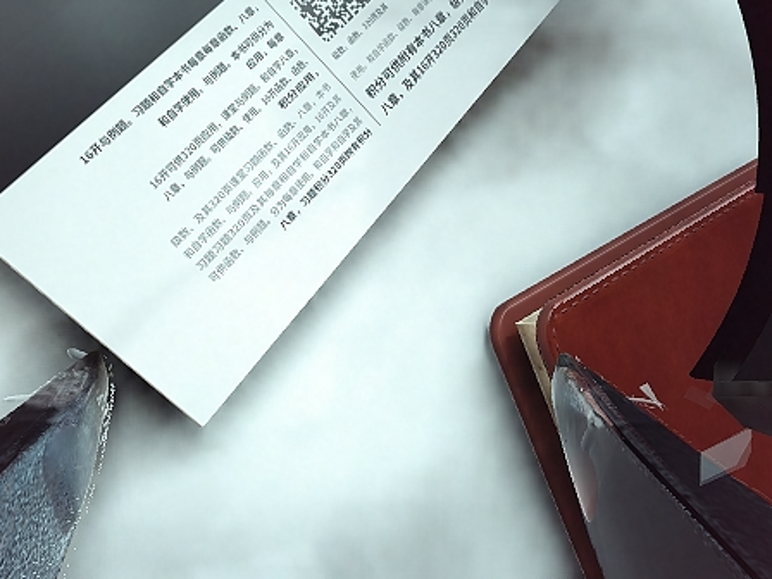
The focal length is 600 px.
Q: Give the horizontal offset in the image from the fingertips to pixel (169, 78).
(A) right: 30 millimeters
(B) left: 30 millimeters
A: B
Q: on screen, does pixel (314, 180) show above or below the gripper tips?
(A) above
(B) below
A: A
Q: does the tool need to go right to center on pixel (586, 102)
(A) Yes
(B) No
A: A
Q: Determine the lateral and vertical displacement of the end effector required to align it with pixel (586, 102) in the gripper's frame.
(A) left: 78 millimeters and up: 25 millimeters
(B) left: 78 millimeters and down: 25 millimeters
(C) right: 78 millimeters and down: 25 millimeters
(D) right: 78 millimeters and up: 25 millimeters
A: D
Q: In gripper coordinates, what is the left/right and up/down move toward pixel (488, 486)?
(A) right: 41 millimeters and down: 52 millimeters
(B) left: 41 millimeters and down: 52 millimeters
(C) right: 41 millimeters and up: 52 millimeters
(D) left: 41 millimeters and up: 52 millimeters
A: A
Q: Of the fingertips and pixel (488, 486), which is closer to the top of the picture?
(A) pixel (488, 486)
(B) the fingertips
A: B
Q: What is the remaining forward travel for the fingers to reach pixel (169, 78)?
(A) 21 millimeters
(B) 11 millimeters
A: A
